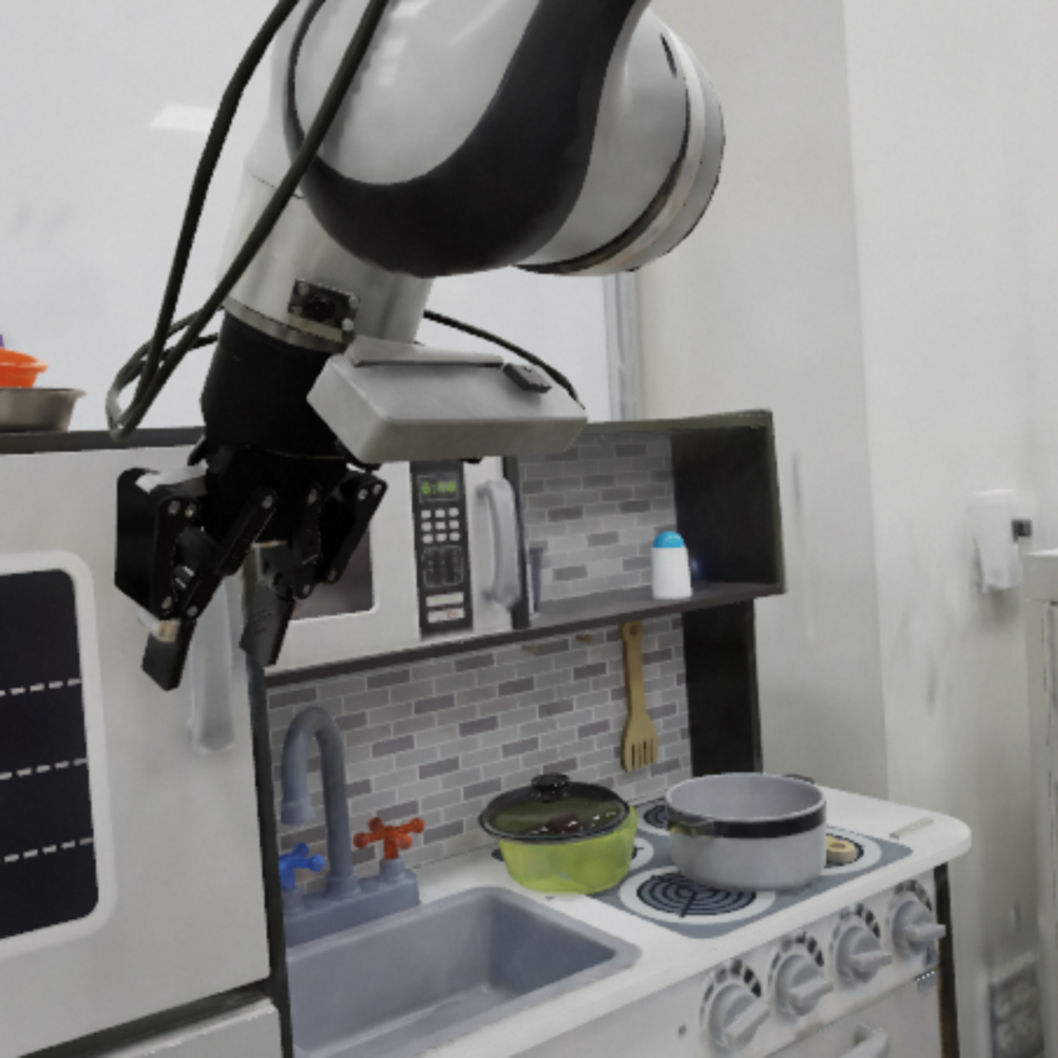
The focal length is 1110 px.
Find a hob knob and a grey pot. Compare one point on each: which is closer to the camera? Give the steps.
Hob knob: pixel (733, 1033), depth ≈ 75.3 cm
Grey pot: pixel (750, 822), depth ≈ 83.2 cm
Depths: 75.3 < 83.2
Answer: hob knob
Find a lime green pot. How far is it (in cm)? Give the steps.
Location: (609, 857)
Edges: (510, 875), (633, 845)
Apparent size = √((633 - 510)² + (875 - 845)²) = 127 px
Physical size ≈ 10.0 cm
Depth = focal length × physical size / apparent size = 1110 × 10.0 / 127 = 87.4 cm
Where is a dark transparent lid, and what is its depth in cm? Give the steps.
Location: (598, 811)
Edges: (484, 808), (629, 808)
Apparent size = 629 - 484 = 145 px
Physical size ≈ 11.6 cm
Depth = focal length × physical size / apparent size = 1110 × 11.6 / 145 = 88.8 cm
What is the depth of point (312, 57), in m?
0.304
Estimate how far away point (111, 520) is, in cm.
53.3
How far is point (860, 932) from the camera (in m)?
0.848
